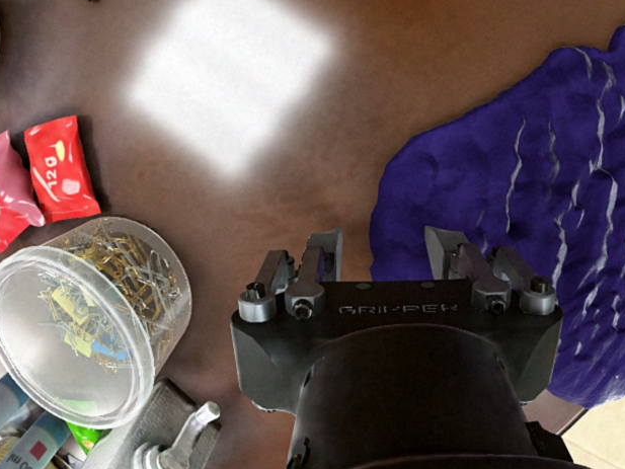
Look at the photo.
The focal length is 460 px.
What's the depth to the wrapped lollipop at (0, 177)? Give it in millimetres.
228 millimetres.
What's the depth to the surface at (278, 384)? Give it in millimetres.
112 millimetres.
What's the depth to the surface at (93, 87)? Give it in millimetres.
232 millimetres.
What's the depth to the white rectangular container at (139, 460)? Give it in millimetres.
216 millimetres.
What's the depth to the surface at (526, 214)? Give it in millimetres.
222 millimetres.
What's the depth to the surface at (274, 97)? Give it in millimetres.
223 millimetres.
